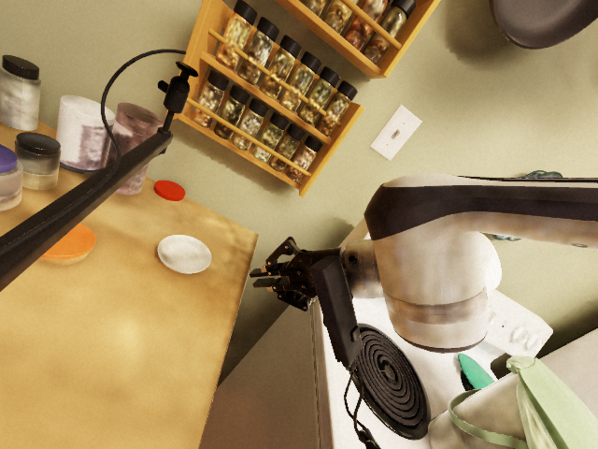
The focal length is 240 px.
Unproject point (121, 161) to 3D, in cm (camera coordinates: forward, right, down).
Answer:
(24.0, -17.8, -6.3)

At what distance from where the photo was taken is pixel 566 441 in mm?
324

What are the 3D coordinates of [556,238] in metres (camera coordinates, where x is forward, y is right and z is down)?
(0.148, 0.158, 0.009)

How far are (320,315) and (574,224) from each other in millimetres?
515

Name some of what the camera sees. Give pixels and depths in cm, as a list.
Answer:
- small white dish [173, 253]: 48.3 cm
- red lid [174, 194]: 61.4 cm
- jar [35, 160]: 40.0 cm
- green round disc [476, 369]: 77.8 cm

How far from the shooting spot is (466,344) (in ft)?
0.708

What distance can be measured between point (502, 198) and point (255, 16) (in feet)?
1.684

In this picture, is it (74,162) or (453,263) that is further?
(74,162)

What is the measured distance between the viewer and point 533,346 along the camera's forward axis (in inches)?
29.48

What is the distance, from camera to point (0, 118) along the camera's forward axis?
0.496 meters

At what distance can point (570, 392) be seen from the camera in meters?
0.468

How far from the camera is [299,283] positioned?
395 mm

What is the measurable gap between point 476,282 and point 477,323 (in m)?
0.037

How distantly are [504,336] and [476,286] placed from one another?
0.765 m

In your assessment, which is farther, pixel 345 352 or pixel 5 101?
pixel 5 101

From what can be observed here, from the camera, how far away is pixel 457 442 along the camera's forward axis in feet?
1.422

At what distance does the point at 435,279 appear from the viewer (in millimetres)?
208

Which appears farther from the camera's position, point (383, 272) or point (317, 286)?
point (317, 286)
